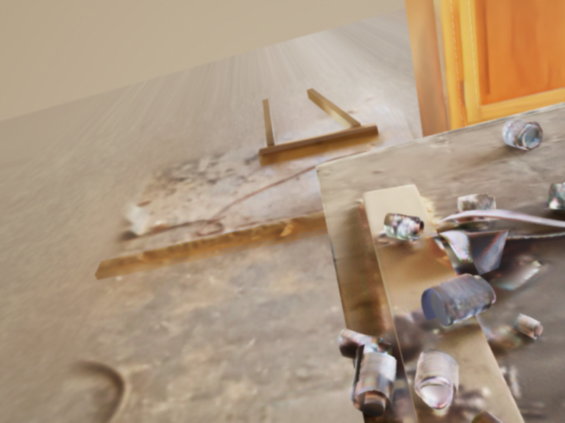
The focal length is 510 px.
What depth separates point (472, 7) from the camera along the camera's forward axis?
1377 mm

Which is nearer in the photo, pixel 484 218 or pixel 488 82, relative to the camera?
pixel 484 218

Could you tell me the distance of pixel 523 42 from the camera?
4.643 ft

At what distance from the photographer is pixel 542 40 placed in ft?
4.627

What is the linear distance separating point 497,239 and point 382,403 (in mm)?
144

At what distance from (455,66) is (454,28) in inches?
4.04

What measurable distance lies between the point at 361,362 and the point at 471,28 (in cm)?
133.8

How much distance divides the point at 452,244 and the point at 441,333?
0.240 feet

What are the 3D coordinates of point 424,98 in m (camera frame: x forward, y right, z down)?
(1.771, 0.489, -0.393)

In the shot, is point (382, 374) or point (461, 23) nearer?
point (382, 374)

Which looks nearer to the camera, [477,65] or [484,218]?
[484,218]

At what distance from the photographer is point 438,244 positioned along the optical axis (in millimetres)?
352

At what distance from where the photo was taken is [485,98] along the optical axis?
4.881 ft

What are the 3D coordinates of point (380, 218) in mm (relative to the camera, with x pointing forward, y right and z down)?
(401, 77, 5)

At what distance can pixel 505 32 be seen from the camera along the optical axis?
4.607 ft

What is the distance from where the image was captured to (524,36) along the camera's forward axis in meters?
1.407

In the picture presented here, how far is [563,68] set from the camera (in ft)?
4.738
